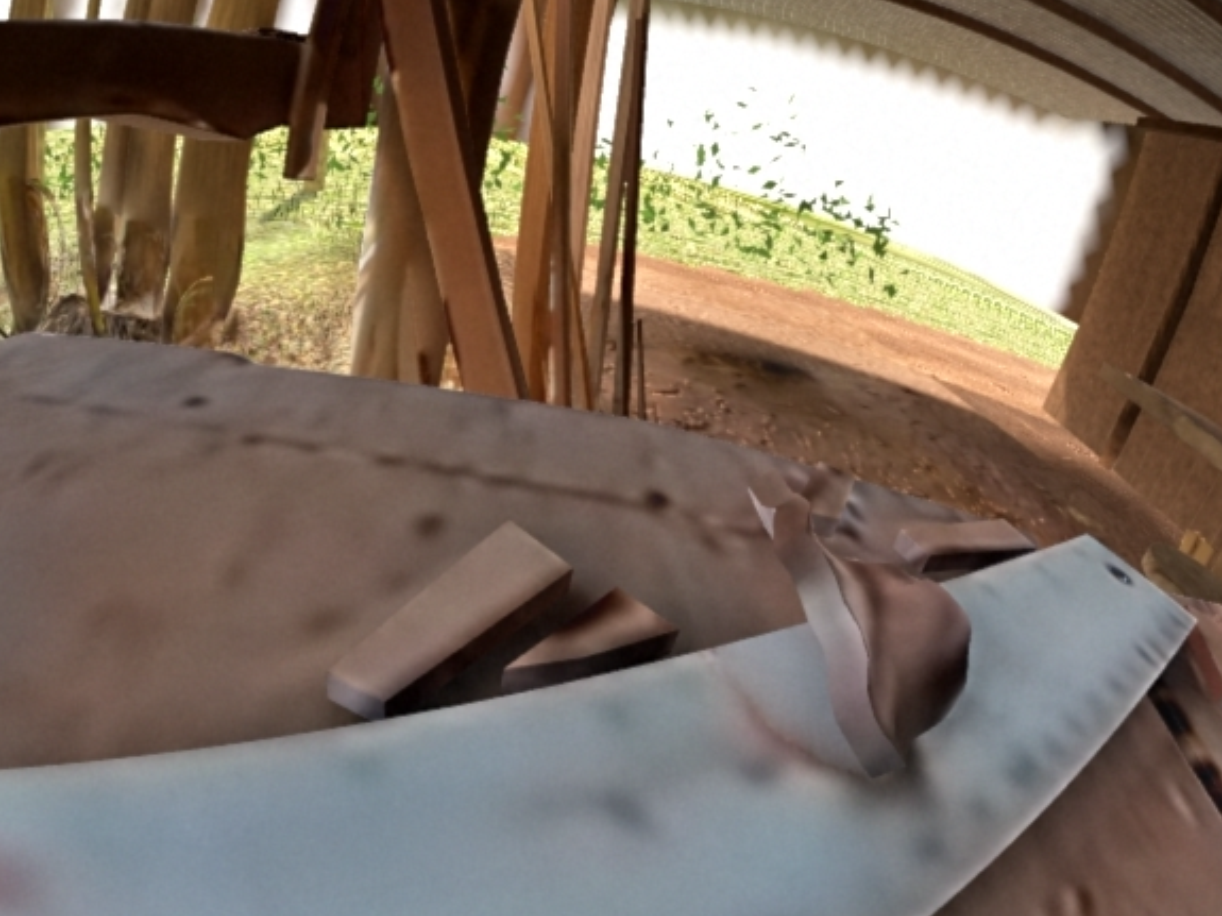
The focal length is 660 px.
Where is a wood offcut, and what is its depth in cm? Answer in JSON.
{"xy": [432, 651], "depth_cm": 7.0}
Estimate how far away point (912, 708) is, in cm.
6.5
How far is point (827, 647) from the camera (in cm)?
6.1
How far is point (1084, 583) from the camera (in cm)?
11.8
